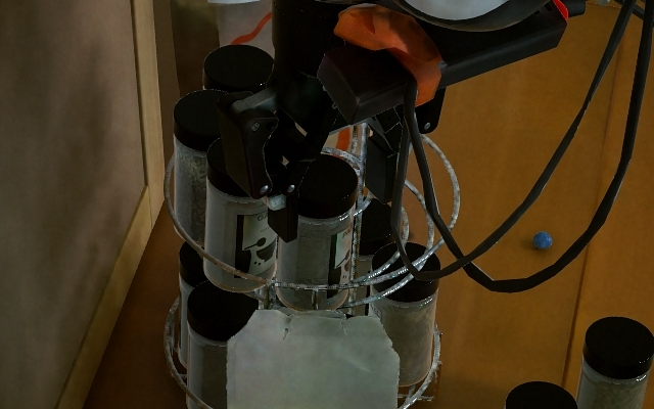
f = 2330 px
Give me the range from the camera to the silver spice rack at <351, 155>. Reply in plain English.
Answer:
I'd estimate 5 feet.
How far away from the viewer does the spot at pixel <108, 272> sit? Reply in plain English.
Answer:
Around 5 feet.
Depth of the spot at pixel <593, 118> from the viewer? Reply in plain English.
Answer:
Looks like 6 feet.
Which one's nearer, the spot at pixel <93, 372> or the spot at pixel <437, 275>? Reply in plain English.
Answer:
The spot at pixel <437, 275> is closest.
The spot at pixel <209, 47> is how far from the camera? Reply in plain English.
Answer:
I'd say 5 feet.
Measure the spot at pixel <572, 142> to the silver spice rack at <351, 155>, straight line. Reply in plain English.
Answer:
About 1 foot, straight-line.
Estimate the camera's range to the spot at pixel <595, 160>. Reply in plain English.
Answer:
About 6 feet.
